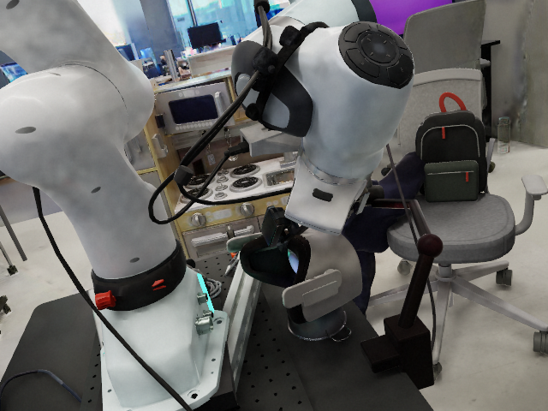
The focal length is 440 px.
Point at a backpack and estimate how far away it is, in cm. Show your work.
Position in the image: (443, 154)
Endpoints: (448, 92), (453, 201)
Span in pixels = sqrt((453 - 448)**2 + (201 - 92)**2) = 109 px
Actual span ~ 37.3 cm
Depth = focal length * actual span / span in pixels = 440 * 37.3 / 109 = 150.6 cm
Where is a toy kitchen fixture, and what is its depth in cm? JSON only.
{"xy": [265, 180], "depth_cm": 175.6}
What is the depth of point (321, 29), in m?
0.393
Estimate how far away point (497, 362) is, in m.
1.406
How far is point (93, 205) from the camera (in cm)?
48.3
